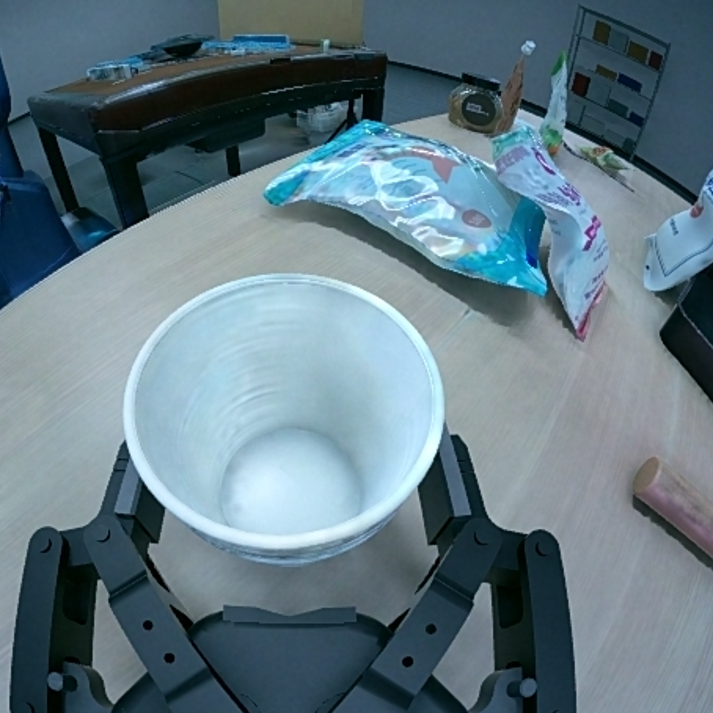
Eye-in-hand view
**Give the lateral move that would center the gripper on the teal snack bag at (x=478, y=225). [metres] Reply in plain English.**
The left/right displacement of the teal snack bag at (x=478, y=225) relative to the tool tip is 0.127 m right.

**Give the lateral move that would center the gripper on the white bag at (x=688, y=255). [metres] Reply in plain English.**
The left/right displacement of the white bag at (x=688, y=255) relative to the tool tip is 0.375 m right.

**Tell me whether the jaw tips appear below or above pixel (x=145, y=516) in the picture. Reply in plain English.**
In the picture, the jaw tips are above pixel (x=145, y=516).

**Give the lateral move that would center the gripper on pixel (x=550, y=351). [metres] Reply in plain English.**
The left/right displacement of pixel (x=550, y=351) relative to the tool tip is 0.170 m right.

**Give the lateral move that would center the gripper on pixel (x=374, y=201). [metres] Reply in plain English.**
The left/right displacement of pixel (x=374, y=201) relative to the tool tip is 0.057 m right.

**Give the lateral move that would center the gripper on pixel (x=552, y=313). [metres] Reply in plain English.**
The left/right displacement of pixel (x=552, y=313) relative to the tool tip is 0.190 m right.

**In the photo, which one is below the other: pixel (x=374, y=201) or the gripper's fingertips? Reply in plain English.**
The gripper's fingertips appear below pixel (x=374, y=201) in the photo.

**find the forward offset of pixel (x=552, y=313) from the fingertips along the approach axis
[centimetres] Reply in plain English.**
Measured along the approach axis, the fingertips are short of pixel (x=552, y=313) by 12.2 cm.

